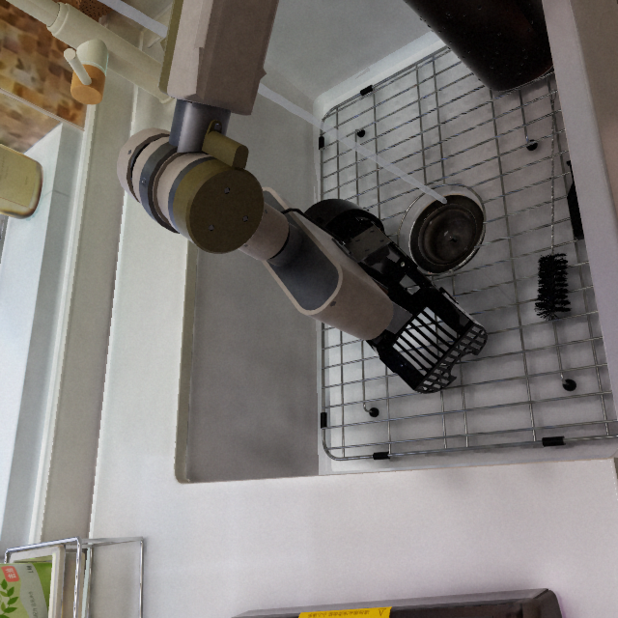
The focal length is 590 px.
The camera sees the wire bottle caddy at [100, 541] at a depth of 585 mm.
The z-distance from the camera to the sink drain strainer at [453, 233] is 792 mm.
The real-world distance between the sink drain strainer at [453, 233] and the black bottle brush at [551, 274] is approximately 202 mm.
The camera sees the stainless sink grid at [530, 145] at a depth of 698 mm.
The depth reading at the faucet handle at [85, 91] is 708 mm.
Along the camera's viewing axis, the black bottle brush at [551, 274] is 610 mm out.
